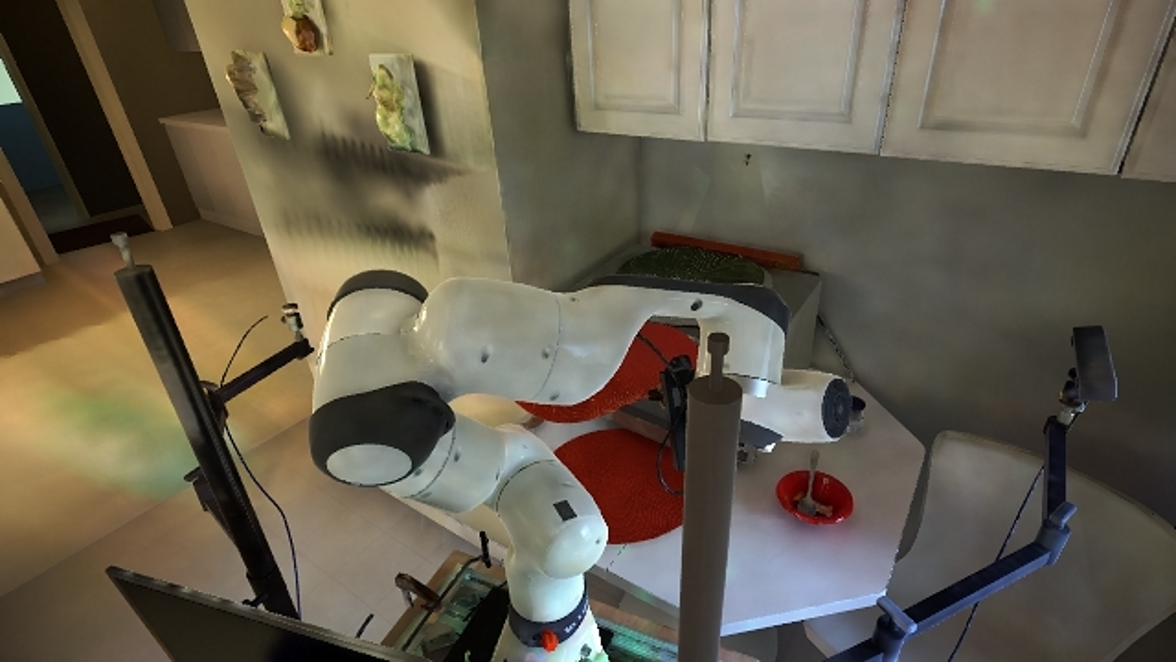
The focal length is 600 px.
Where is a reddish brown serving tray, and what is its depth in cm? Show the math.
Pixel: (660, 238)
Edge pixels: (650, 238), (799, 264)
Apparent size = √((799 − 650)² + (264 − 238)²) = 151 px
Physical size ≈ 43.2 cm
Distance from the camera = focal length × physical size ÷ apparent size = 600 × 43.2 ÷ 151 = 171.7 cm
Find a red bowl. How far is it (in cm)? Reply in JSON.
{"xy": [787, 486], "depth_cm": 127.3}
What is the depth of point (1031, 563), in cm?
65.8
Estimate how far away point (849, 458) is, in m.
1.390
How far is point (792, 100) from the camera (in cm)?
113.6
